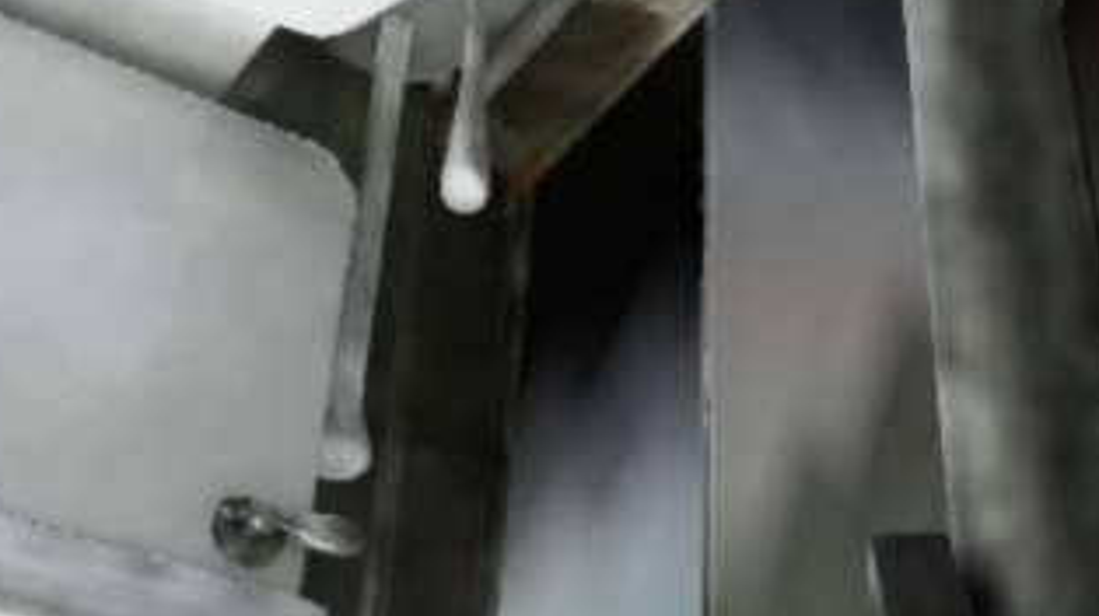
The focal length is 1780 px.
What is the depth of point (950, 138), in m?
0.193
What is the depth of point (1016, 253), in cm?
18.1
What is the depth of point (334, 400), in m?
1.208
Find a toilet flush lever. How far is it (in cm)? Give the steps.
Pixel: (330, 537)
Edge pixels: (220, 501), (363, 544)
Size in the image = sqrt((363 - 220)**2 + (544 - 501)**2) = 149 px
Real size ~ 8.2 cm
Depth = focal length * real size / size in the image = 1780 * 8.2 / 149 = 98.0 cm
